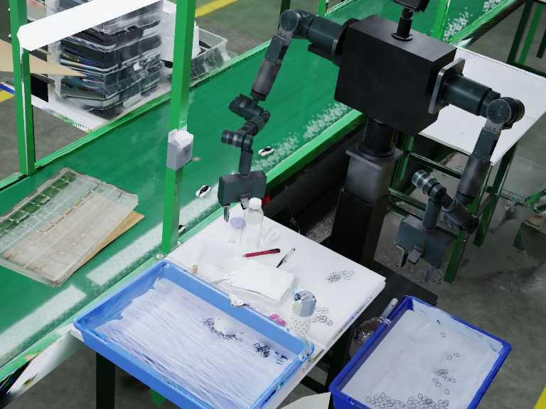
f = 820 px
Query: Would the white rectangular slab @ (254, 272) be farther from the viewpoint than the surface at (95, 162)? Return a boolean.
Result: False
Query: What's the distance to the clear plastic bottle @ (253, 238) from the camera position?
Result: Approx. 2.61m
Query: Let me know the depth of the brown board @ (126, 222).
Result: Approx. 2.73m
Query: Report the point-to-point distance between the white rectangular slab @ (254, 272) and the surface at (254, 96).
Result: Approx. 0.66m
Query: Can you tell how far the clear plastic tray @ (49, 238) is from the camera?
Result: Approx. 2.57m
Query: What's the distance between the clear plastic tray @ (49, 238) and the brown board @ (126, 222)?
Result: Approx. 0.27m
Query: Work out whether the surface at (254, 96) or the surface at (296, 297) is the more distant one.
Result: The surface at (254, 96)
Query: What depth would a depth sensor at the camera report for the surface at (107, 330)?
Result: Approx. 2.26m
